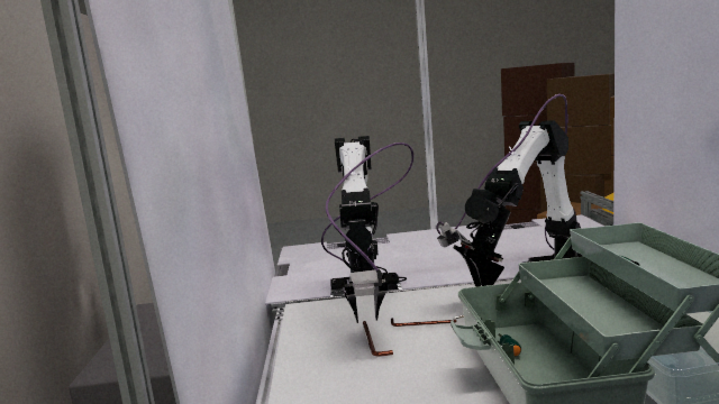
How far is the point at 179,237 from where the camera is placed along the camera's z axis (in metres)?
0.845

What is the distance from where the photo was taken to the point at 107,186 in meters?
0.668

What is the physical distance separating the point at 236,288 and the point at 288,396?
0.272m

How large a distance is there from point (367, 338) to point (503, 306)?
1.062 ft

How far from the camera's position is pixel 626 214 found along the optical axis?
1839 mm

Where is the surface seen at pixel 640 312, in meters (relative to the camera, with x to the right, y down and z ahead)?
(0.534, 0.210, 1.021)

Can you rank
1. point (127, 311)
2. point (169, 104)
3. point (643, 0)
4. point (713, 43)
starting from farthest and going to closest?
point (643, 0)
point (713, 43)
point (169, 104)
point (127, 311)

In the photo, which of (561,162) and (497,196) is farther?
(561,162)

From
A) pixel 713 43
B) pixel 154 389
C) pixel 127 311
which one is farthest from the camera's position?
pixel 154 389

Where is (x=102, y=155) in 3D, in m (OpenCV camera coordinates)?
(-0.313, -0.057, 0.657)

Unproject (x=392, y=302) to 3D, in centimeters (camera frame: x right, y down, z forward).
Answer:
(9.1, 27.6, 147.9)

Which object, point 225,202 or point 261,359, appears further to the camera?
point 261,359

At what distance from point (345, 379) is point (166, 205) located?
0.533 meters

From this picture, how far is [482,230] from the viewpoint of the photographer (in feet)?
4.272

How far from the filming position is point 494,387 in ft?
3.377

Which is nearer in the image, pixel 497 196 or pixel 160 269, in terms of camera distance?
pixel 160 269

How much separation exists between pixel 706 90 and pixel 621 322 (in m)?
0.771

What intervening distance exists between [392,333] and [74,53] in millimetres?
927

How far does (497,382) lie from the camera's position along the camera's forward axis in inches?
40.59

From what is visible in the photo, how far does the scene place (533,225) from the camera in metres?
2.101

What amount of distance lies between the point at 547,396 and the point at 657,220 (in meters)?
1.062

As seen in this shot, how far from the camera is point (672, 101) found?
1530 mm

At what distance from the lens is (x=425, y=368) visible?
1120 mm
